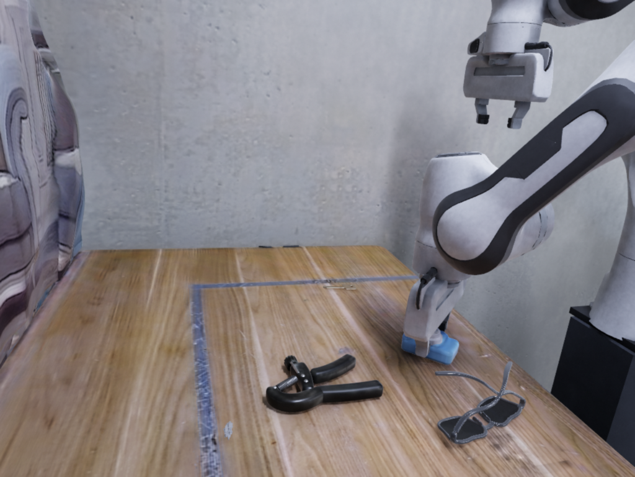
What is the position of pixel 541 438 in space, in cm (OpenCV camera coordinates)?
(27.4, 24.5, 57.1)

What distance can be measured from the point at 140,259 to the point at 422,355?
656 millimetres

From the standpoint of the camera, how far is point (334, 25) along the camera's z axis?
41.31 inches

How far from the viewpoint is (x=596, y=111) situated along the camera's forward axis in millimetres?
442

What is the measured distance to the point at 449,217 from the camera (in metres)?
0.537

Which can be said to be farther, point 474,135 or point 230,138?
point 474,135

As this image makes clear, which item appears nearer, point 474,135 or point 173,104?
point 173,104

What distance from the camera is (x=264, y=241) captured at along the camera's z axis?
3.844 ft

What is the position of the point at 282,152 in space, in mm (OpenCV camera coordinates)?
(-83, -204, 1111)

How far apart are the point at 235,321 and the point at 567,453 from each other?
51.0 centimetres

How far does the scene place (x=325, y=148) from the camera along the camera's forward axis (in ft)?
3.718

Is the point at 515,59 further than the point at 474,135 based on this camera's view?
No

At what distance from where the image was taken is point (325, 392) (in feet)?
1.960

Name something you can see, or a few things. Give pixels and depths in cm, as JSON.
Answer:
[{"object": "glasses", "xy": [456, 433], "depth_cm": 53.7}, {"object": "black grip trainer", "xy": [301, 402], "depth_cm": 57.7}]

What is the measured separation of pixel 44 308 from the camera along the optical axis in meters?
0.792

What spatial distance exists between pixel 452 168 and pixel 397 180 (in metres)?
0.584

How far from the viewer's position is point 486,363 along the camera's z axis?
0.725 meters

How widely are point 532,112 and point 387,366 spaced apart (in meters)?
0.883
